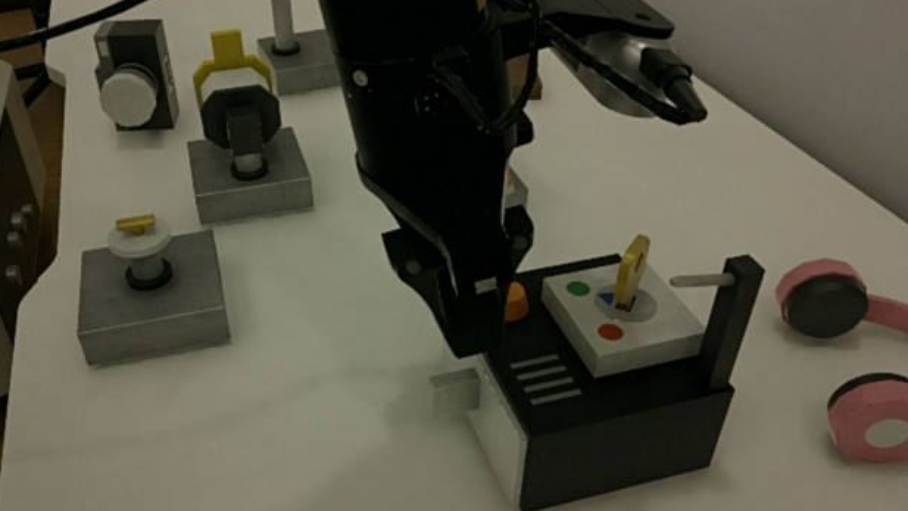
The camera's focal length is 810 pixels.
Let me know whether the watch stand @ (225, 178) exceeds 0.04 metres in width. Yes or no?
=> Yes.
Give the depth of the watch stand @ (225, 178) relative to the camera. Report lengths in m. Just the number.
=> 0.586
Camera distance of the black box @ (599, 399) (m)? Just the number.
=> 0.367
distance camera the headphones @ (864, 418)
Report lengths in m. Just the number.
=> 0.385
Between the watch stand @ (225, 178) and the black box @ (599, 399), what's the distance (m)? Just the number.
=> 0.328
